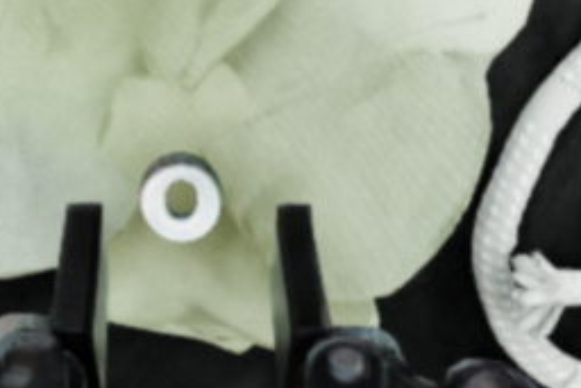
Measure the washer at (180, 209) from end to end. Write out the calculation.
Actual size ≈ 2.2 cm
Edges: (180, 152), (180, 242)
Size in the image = 242 - 152 = 90 px
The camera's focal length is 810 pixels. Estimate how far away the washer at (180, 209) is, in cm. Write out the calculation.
Distance from the camera = focal length * actual size / size in the image = 810 * 2.2 / 90 = 19.8 cm
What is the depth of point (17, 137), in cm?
20.3
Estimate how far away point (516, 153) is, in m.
0.257
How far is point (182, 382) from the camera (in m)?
0.267
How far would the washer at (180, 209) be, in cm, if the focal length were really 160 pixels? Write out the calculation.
Distance from the camera = focal length * actual size / size in the image = 160 * 2.2 / 90 = 3.9 cm
